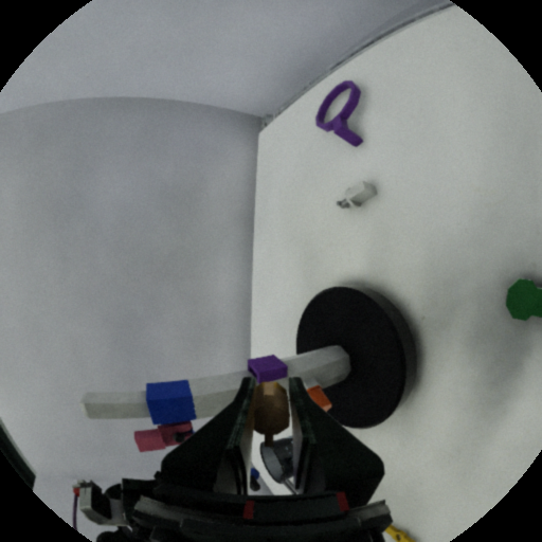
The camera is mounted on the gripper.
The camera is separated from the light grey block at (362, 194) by 0.233 metres.
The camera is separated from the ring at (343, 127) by 0.226 metres.
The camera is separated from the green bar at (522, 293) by 0.085 metres.
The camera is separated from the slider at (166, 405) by 0.147 metres.
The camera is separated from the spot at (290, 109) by 0.388 metres.
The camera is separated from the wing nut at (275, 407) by 0.099 metres.
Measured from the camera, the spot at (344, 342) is 0.244 metres away.
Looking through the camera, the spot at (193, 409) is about 0.158 metres away.
